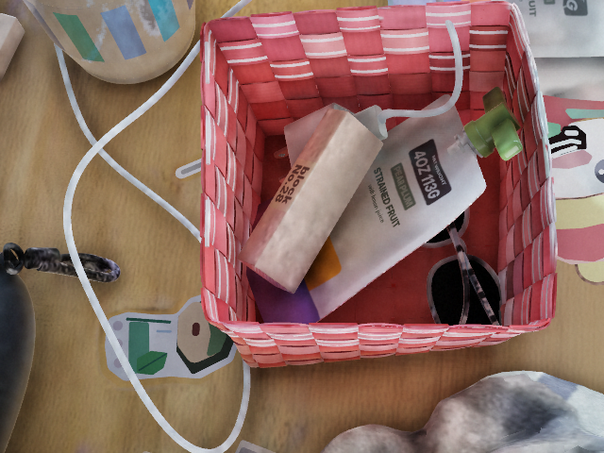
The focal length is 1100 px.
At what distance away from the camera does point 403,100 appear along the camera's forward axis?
0.493 m

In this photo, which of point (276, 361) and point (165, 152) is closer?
point (276, 361)

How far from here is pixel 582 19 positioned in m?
0.514

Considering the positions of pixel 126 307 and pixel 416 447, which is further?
pixel 126 307

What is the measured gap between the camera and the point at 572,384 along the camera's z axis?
465mm

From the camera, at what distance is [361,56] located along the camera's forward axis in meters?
0.464

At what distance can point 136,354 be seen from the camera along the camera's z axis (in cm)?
49.0

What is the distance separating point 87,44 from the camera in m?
0.488

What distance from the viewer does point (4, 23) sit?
1.769ft

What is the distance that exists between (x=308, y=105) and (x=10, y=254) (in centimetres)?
14.6

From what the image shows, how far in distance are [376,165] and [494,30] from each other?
7.7 centimetres

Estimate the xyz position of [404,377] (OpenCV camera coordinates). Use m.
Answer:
(0.044, 0.066, 0.476)

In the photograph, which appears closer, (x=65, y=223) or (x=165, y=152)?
(x=65, y=223)

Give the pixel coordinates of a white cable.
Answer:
(169, 431)

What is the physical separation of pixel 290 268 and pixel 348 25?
102 mm

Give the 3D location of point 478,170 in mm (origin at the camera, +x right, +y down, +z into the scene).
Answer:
(70, -22, 432)

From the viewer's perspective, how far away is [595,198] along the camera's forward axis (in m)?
0.495

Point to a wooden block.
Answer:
(298,198)

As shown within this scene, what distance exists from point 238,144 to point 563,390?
172mm
